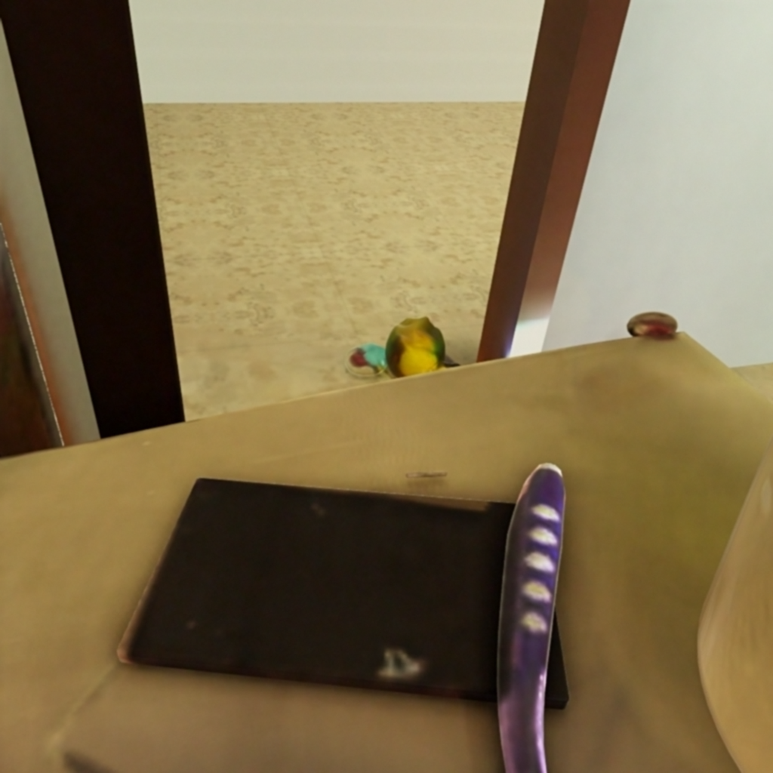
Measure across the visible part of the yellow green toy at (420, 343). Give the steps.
Real size ≈ 13.3 cm
Edges: (385, 351), (443, 339)
Size in the image = sqrt((443 - 385)^2 + (351 - 339)^2) = 59 px
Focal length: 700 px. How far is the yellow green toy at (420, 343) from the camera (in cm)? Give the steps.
Depth = focal length * real size / size in the image = 700 * 13.3 / 59 = 157.8 cm
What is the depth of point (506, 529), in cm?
23.7
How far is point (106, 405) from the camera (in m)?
0.322
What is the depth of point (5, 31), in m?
0.224
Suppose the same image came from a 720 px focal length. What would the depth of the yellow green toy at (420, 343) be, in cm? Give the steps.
Depth = focal length * real size / size in the image = 720 * 13.3 / 59 = 162.3 cm
